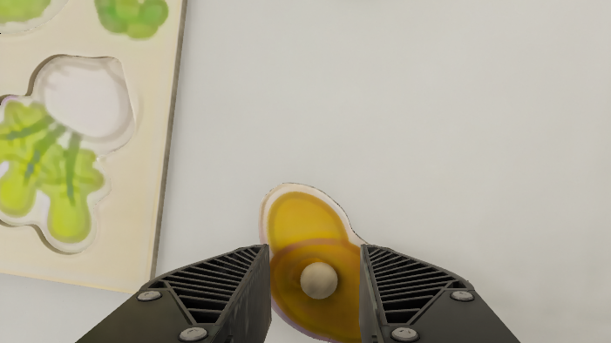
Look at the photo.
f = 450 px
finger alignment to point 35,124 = 10 cm to the left; 5 cm up
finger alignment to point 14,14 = 10 cm to the left; 9 cm up
